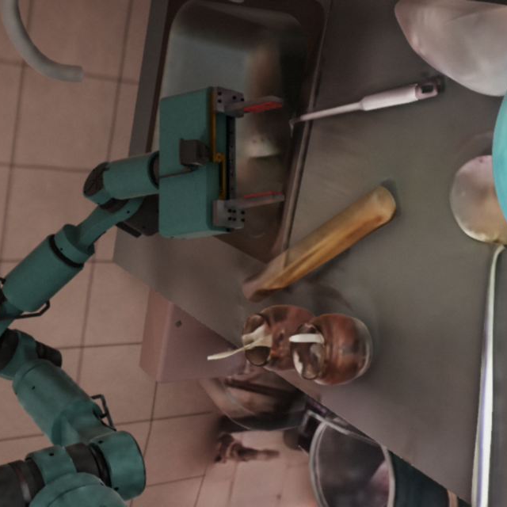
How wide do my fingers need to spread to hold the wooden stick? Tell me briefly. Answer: Somewhere near 1.6 in.
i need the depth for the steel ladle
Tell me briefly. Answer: Close to 34.4 in.
